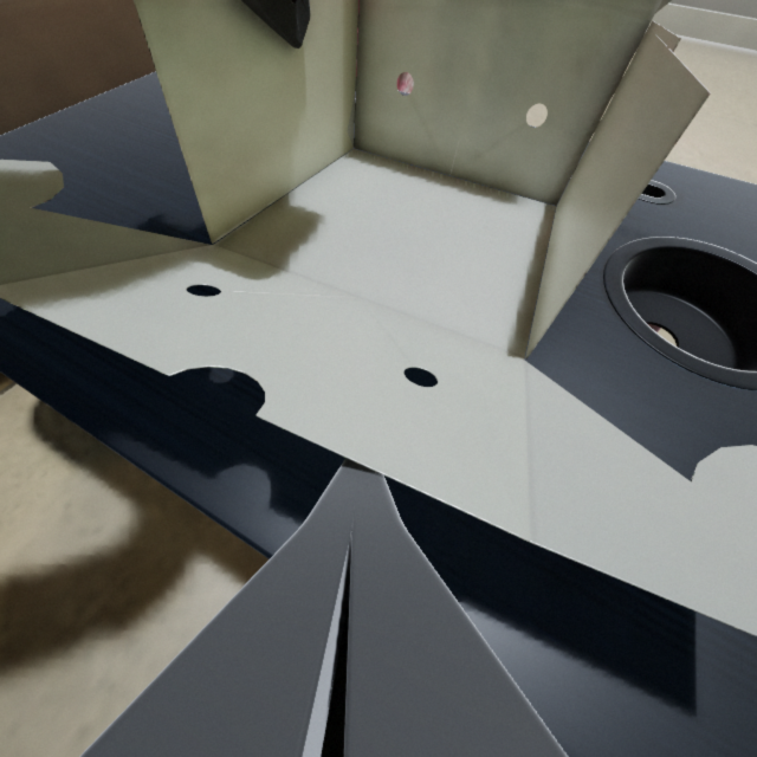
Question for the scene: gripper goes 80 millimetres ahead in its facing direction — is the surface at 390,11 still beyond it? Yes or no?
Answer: yes
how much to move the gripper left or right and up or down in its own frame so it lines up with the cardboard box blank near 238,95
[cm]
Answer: left by 5.1, then up by 9.1
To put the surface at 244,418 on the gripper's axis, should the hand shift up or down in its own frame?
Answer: down
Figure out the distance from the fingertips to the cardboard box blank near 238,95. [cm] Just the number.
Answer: 15.0
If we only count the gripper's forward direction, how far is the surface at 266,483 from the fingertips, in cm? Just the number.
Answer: 2.2
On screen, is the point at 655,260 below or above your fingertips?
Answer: above
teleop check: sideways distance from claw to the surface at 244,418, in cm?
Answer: left by 5.1
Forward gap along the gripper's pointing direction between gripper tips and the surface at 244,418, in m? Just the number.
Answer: 0.045
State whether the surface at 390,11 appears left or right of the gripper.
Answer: right
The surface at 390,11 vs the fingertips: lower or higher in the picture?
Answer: higher
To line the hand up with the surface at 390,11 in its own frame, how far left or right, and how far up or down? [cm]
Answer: right by 1.0, then up by 13.8
